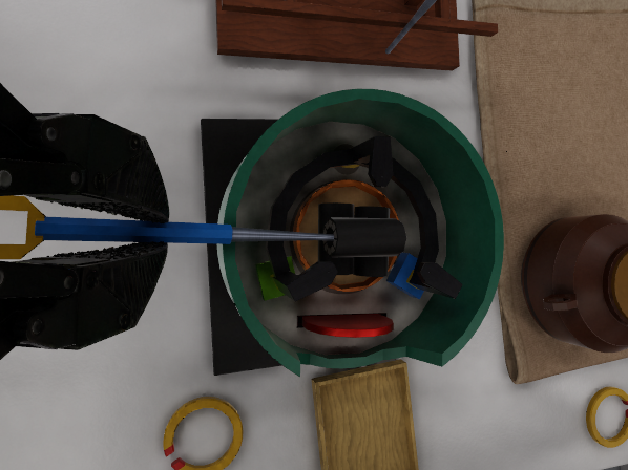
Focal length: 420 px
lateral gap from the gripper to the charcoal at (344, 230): right: 3.5 inches
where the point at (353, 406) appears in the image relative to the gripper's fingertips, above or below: below
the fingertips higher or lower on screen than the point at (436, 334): higher
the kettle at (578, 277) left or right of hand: right
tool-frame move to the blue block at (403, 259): right: 5.2 inches / down: 0.7 inches / forward: 4.3 inches
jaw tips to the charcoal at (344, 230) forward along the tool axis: 2.0 inches
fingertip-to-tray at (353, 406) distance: 9.2 inches
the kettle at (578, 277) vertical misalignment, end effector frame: down: 1.3 inches
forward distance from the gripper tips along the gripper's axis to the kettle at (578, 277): 6.2 inches
